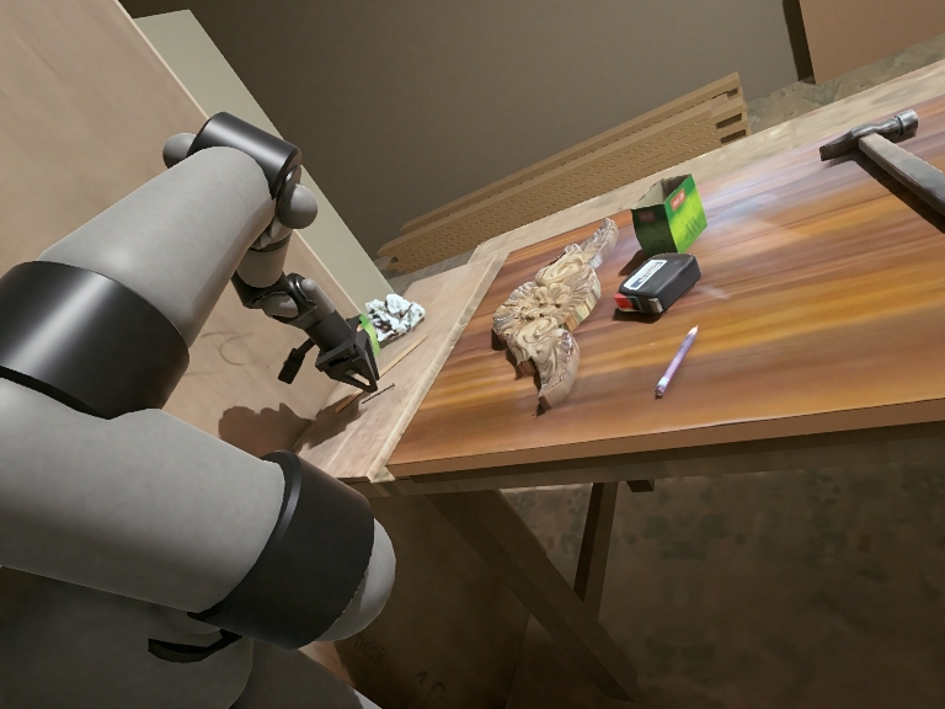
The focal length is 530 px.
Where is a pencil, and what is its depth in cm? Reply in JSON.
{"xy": [663, 384], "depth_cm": 48.2}
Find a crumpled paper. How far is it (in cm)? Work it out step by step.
Position in the image: (398, 316)
Edges: (388, 295), (402, 332)
Size in pixels = √((402 - 388)² + (332 - 295)²) = 40 px
Real size ≈ 7.8 cm
Distance from the camera = focal length · real size / size in pixels = 530 · 7.8 / 40 = 103.3 cm
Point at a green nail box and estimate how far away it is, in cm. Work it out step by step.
Position in the image: (658, 228)
Edges: (633, 227), (702, 207)
Size in pixels = √((702 - 633)² + (227 - 207)²) = 72 px
Real size ≈ 9.6 cm
Distance from the camera = focal length · real size / size in pixels = 530 · 9.6 / 72 = 70.7 cm
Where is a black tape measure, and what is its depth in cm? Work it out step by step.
Position in the image: (657, 284)
Edges: (628, 311), (688, 253)
Size in pixels = √((688 - 628)² + (311 - 253)²) = 83 px
Real size ≈ 9.3 cm
Distance from the camera = focal length · real size / size in pixels = 530 · 9.3 / 83 = 59.4 cm
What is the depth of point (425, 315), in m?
1.018
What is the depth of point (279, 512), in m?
0.270
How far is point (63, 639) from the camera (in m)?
0.248
